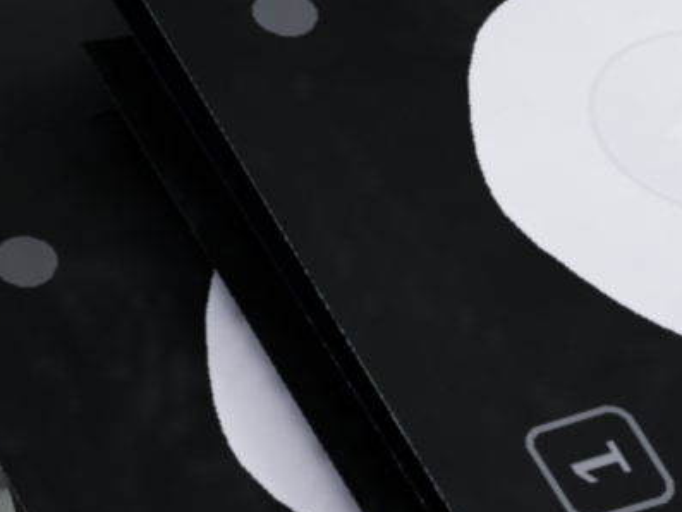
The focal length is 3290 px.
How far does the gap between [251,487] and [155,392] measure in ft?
0.068

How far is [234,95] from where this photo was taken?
451mm

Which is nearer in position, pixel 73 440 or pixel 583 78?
pixel 73 440

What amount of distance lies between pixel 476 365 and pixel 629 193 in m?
0.038

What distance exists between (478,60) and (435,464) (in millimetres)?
75

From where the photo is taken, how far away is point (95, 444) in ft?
1.394

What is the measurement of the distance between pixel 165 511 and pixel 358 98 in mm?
69

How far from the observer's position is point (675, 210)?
17.25 inches

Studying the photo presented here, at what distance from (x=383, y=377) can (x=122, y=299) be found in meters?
0.046

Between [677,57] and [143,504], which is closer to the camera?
[143,504]

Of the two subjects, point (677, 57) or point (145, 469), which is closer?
point (145, 469)

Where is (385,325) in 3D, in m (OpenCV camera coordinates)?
(0.006, 0.009, 0.422)

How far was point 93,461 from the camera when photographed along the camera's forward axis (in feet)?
1.386

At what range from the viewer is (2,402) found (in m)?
0.427

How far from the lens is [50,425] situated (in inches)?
16.78

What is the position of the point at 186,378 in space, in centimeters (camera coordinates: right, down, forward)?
(-2.0, 1.6, 43.4)

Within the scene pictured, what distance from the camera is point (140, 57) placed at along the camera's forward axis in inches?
18.70

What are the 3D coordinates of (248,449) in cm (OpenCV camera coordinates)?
(-1.2, 2.5, 42.5)

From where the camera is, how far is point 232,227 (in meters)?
0.451

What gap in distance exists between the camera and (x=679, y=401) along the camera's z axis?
1.362 ft
